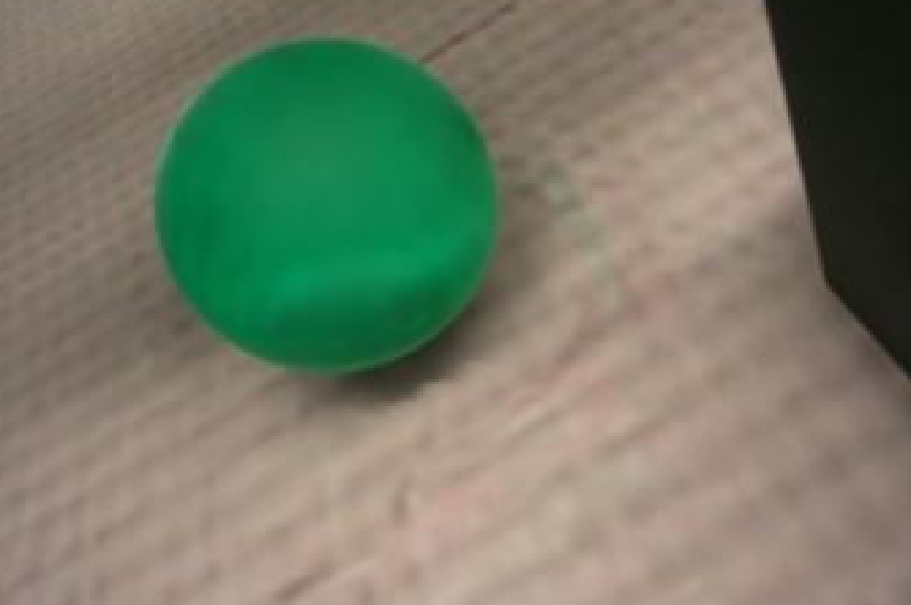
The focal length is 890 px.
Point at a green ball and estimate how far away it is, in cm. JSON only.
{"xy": [285, 186], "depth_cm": 13.7}
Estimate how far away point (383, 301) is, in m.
0.145
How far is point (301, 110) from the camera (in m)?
0.141
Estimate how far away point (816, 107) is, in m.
0.115
